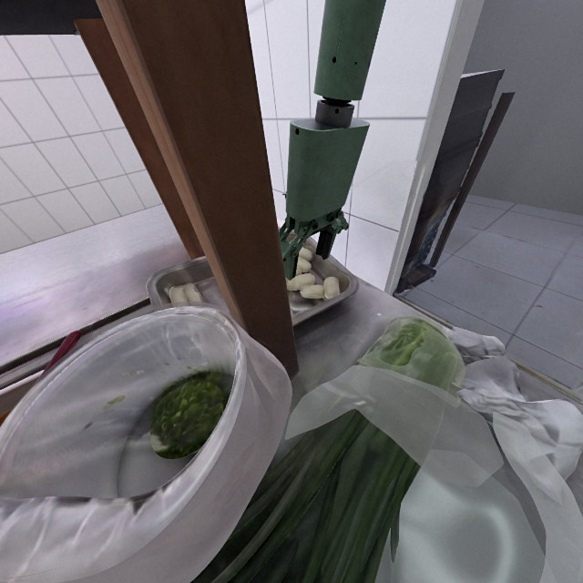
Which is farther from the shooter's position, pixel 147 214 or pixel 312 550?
pixel 147 214

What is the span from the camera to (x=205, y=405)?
21.5cm

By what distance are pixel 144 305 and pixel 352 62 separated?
43.6 centimetres

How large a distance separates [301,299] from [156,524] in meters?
0.325

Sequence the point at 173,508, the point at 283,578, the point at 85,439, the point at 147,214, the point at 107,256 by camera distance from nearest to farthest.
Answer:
the point at 173,508 → the point at 283,578 → the point at 85,439 → the point at 107,256 → the point at 147,214

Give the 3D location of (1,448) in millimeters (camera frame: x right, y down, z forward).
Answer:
(-180, 97, 136)

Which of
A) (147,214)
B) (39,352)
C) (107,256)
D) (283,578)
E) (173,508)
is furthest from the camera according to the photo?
(147,214)

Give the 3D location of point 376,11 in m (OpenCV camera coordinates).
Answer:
(0.063, -0.208, 0.162)

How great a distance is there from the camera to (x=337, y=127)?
0.704 feet

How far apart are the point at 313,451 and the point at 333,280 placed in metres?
0.272

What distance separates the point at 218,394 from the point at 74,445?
0.112m

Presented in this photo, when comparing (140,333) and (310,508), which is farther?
(140,333)

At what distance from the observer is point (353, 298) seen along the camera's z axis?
1.322ft

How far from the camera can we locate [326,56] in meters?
0.182

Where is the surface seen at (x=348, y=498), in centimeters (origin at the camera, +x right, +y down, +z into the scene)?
(4.2, 15.4, 16.3)

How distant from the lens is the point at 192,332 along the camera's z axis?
221 mm

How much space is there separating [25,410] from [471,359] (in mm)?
453

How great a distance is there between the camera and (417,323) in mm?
281

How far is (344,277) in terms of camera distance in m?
0.401

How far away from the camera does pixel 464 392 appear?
209mm

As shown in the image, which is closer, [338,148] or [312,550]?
[312,550]

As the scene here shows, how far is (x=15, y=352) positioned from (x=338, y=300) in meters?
0.496

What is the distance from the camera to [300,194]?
243 mm
